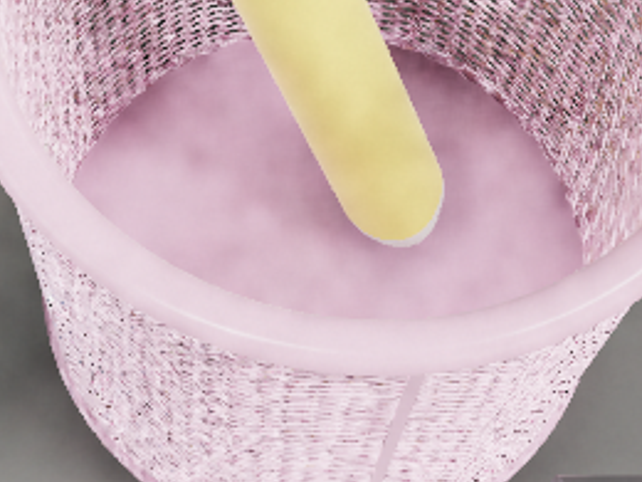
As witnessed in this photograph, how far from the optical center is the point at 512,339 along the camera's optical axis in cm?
19.8

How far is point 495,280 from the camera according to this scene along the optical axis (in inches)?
11.93

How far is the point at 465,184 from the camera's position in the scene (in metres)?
0.31

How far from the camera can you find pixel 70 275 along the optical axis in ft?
0.73

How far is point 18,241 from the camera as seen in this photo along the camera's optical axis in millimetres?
304

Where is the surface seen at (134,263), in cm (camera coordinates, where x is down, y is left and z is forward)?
(0.2, 1.8, 19.8)

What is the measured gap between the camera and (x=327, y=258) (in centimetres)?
30.3

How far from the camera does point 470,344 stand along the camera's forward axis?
197 millimetres

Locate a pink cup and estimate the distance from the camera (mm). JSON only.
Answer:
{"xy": [213, 233], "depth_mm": 303}

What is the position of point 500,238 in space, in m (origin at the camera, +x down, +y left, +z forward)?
(0.000, -0.027, 0.305)

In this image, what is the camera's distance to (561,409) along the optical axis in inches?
11.65
